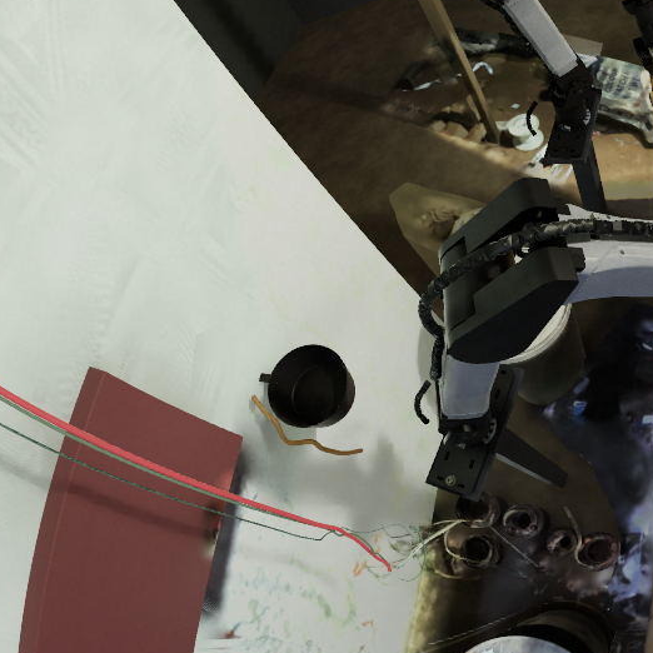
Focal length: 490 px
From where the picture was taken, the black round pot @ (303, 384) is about 84.3 centimeters away.
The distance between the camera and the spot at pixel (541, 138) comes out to 171.5 centimeters.
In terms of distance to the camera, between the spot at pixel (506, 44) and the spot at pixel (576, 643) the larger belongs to the spot at pixel (506, 44).
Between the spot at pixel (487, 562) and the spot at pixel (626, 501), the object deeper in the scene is the spot at pixel (487, 562).
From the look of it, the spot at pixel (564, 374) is 113.5 centimeters from the camera.
